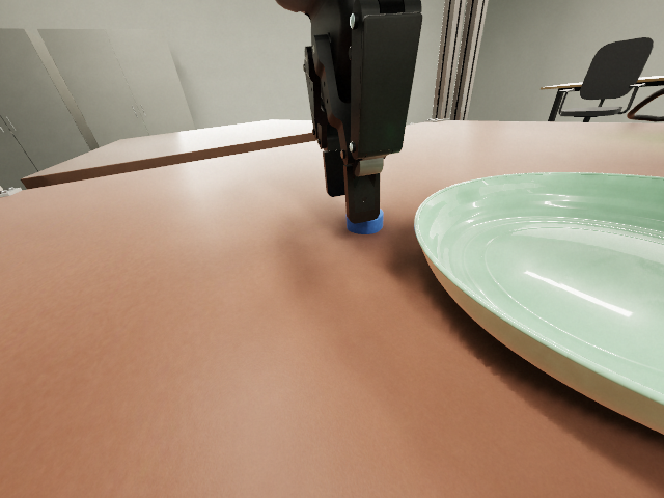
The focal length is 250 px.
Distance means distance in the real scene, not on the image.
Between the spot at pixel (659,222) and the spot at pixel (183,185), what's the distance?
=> Approx. 52 centimetres.
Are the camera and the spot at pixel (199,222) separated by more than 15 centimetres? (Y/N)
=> Y.
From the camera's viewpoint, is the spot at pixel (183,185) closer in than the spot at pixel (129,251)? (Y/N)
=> N.
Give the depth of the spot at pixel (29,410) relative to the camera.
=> Approx. 10 centimetres.
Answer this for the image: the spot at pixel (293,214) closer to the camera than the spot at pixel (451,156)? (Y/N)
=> Y.
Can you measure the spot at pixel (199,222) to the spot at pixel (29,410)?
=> Approx. 18 centimetres.
